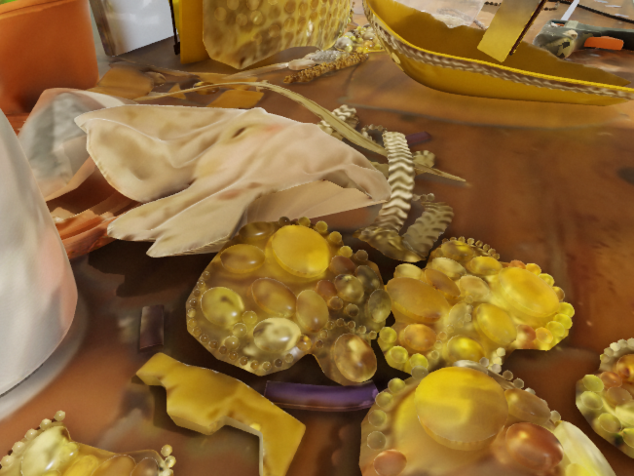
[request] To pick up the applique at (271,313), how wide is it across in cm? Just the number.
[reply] 7.4
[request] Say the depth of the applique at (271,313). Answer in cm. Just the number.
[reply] 15.7
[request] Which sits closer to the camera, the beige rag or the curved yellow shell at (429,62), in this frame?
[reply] beige rag
